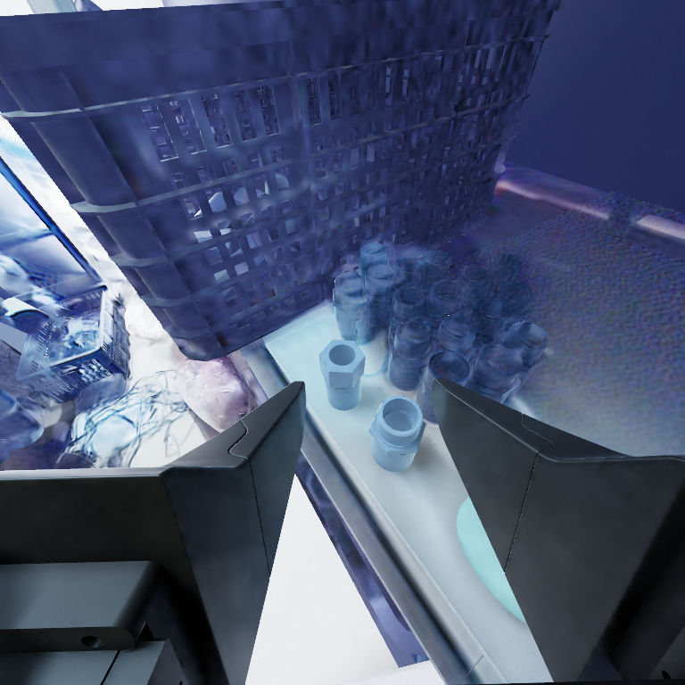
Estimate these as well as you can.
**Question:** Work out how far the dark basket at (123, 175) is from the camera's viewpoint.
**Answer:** 162mm.

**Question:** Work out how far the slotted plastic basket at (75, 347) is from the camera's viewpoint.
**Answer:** 1071mm.

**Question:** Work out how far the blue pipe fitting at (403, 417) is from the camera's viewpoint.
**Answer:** 193mm.

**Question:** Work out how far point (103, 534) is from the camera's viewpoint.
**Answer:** 37mm.

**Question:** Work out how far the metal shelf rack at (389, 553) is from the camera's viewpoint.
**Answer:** 174mm.

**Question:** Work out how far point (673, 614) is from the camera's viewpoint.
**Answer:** 39mm.

